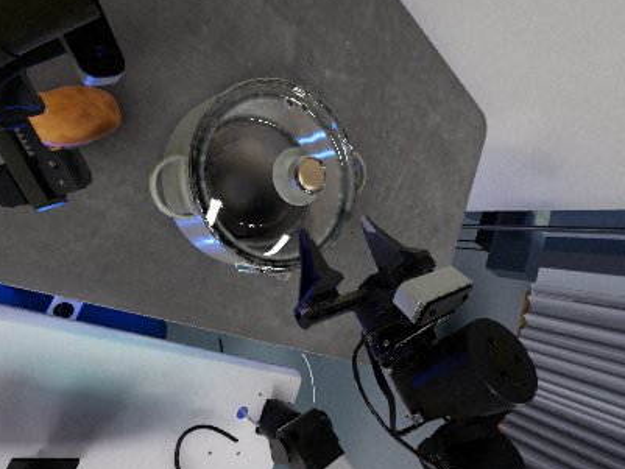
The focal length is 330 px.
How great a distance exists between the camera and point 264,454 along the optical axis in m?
0.574

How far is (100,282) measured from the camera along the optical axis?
0.444 metres

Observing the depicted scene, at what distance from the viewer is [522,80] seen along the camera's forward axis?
802 millimetres

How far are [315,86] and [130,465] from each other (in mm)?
645

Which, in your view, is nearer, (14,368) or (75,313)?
(14,368)

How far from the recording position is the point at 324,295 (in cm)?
28.7

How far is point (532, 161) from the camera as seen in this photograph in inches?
42.66

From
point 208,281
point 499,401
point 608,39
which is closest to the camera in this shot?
point 499,401

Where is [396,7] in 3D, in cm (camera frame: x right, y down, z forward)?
(19.2, -49.3, 72.3)

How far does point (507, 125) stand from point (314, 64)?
69.4 cm

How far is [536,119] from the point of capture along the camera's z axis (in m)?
0.902

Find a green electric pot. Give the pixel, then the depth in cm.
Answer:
[176,145], 40.5 cm

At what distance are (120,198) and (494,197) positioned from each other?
56.49 inches

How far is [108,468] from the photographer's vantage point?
0.448m

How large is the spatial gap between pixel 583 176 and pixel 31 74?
1396 mm

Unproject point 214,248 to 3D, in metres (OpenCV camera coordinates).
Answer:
(-0.114, 0.019, 0.419)

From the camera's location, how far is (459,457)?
0.243 metres

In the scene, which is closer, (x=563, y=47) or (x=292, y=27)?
(x=292, y=27)

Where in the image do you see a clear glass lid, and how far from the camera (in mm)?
[271, 153], 391 mm
